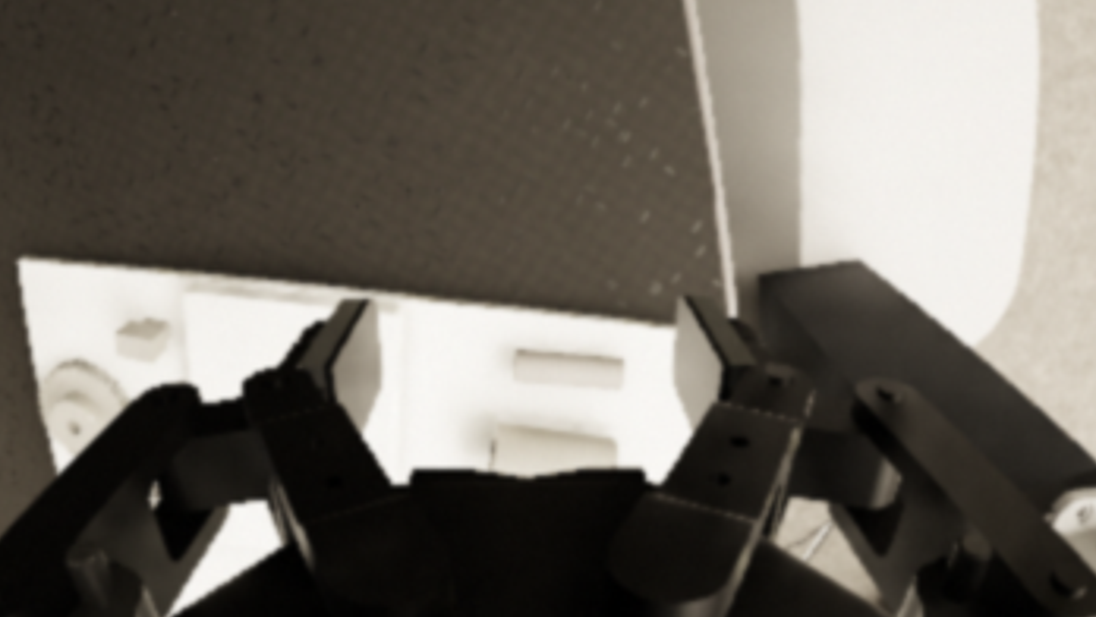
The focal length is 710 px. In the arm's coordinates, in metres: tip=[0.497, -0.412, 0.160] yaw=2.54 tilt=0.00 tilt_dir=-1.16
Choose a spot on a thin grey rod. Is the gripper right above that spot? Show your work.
Thin grey rod: at (527, 366)
Where the gripper would land: (528, 186)
Offset right in the picture ≈ -0.001 m
Offset up in the picture ≈ -0.077 m
Picture right, in the arm's axes = (cos(yaw), sin(yaw)) = (cos(2.54), sin(2.54)) = (-0.824, 0.566)
Picture up, in the arm's axes = (-sin(yaw), cos(yaw)) = (-0.566, -0.824)
Move = offset right × picture right + offset up × picture up = -0.001 × (-0.824, 0.566) + (-0.077) × (-0.566, -0.824) = (0.044, 0.063) m
Goal = tip + move = (0.497, -0.412) + (0.044, 0.063) = (0.541, -0.349) m
Distance to move = √(0.044² + 0.063²) = 0.077 m
Lined up (within 0.02 m)? 0.077 ≥ 0.02, so no
